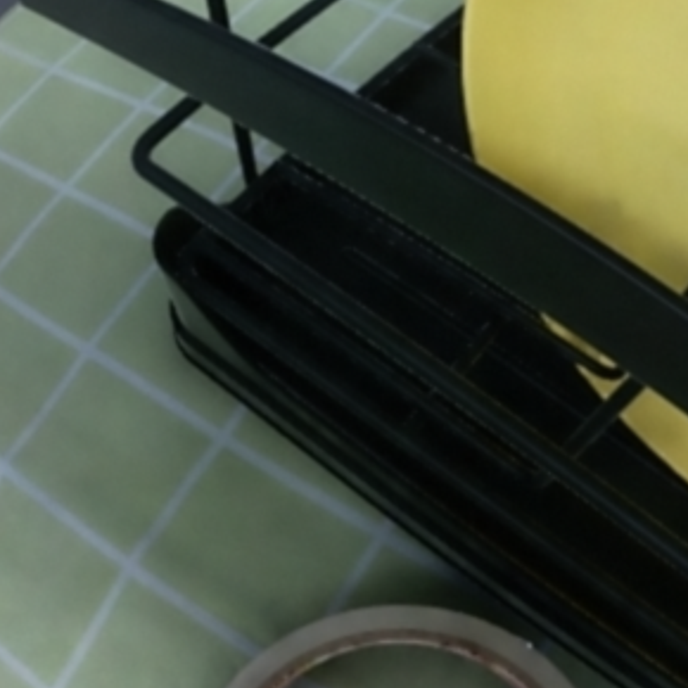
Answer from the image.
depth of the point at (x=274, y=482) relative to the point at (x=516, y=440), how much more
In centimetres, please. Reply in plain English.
Estimated 7.8 cm.
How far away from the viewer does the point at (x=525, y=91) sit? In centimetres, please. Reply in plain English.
12.7 cm.
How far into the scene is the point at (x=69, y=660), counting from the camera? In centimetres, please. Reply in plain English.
I'd say 16.3 cm.
